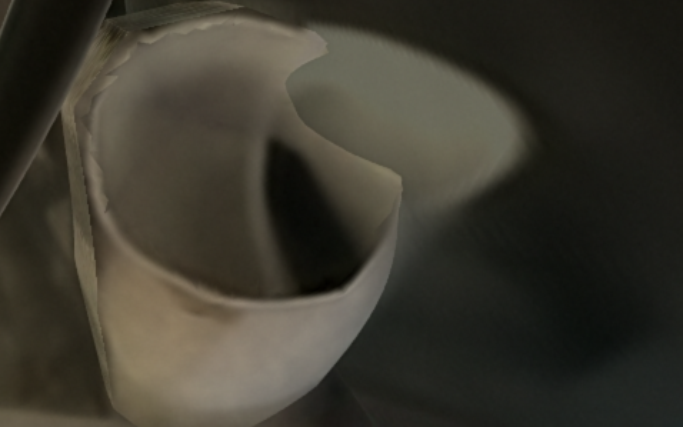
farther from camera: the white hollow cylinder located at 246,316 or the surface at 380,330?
surface at 380,330
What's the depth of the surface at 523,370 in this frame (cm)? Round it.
26
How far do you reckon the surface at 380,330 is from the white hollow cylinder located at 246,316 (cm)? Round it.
9
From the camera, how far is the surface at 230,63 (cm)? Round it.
31
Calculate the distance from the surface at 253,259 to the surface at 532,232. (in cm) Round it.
7
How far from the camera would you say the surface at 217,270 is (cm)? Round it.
26
